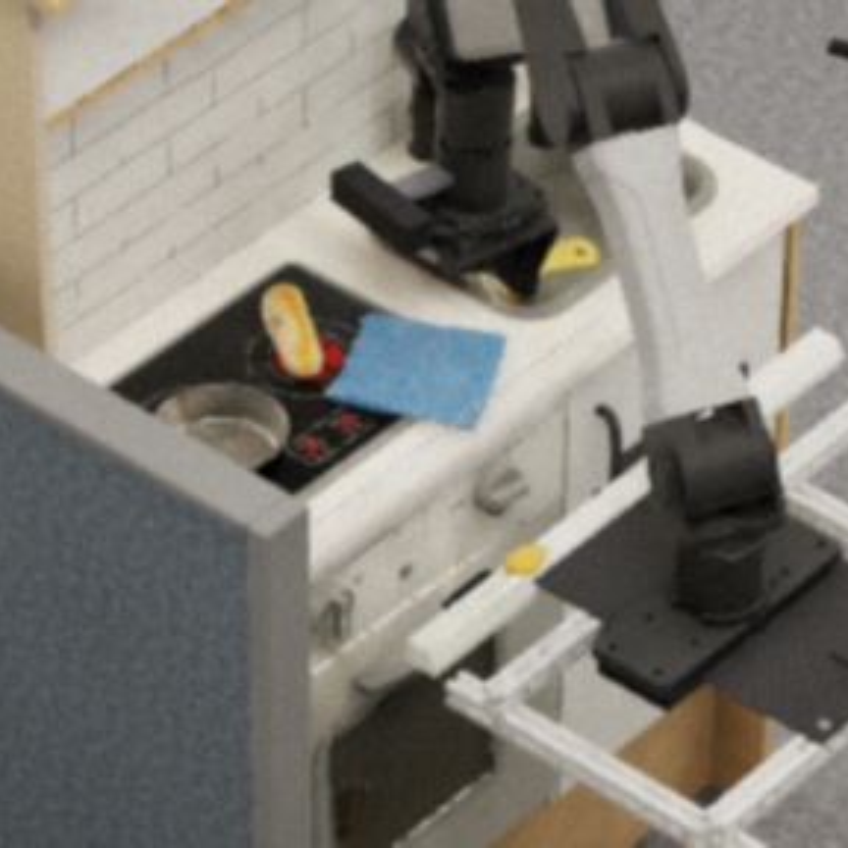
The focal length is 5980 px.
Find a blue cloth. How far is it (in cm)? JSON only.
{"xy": [381, 381], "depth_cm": 434.4}
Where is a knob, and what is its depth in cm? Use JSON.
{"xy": [493, 478], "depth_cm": 434.6}
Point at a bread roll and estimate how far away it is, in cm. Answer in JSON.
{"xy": [290, 304], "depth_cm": 437.8}
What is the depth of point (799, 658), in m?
4.12
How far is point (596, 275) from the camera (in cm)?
444.9
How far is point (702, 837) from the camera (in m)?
4.02
